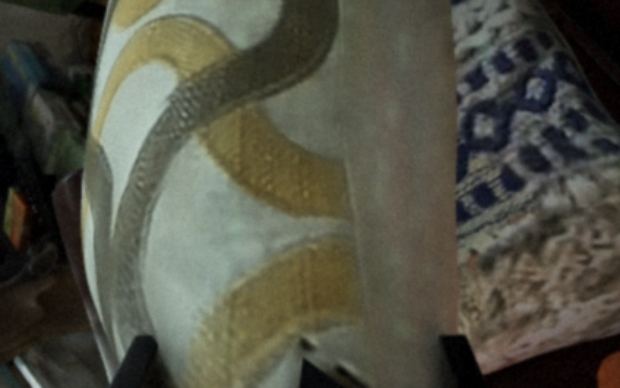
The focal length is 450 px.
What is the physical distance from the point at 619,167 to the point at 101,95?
0.287m

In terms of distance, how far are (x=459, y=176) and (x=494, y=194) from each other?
0.092 ft

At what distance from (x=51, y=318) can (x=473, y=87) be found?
1.233m

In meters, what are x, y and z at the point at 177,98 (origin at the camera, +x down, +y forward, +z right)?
(-0.030, 0.142, -0.042)

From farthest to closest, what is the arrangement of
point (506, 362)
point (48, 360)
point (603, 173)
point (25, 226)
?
point (48, 360) → point (25, 226) → point (506, 362) → point (603, 173)

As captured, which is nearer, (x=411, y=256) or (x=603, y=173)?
(x=411, y=256)

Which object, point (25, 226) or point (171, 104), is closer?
point (171, 104)

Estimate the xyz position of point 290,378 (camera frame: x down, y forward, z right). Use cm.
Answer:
(3.6, 8.9, -0.4)

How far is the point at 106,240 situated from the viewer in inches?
5.69

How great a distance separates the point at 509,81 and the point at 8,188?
4.396ft

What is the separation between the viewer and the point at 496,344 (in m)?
0.308

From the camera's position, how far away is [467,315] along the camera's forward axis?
310 mm

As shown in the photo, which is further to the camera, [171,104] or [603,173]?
[603,173]

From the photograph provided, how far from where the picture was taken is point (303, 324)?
0.096 m

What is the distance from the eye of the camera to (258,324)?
0.098 metres

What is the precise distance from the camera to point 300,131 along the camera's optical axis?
5.11 inches

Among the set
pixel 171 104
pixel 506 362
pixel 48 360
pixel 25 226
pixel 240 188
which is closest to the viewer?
pixel 240 188

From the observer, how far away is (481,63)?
31.9cm

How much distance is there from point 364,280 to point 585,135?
251 mm

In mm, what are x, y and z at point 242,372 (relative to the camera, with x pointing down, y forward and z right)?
(38, 95, -14)

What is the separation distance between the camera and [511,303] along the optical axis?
0.958 ft

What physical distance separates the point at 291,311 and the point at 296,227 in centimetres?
2.2

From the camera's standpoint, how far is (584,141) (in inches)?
11.19
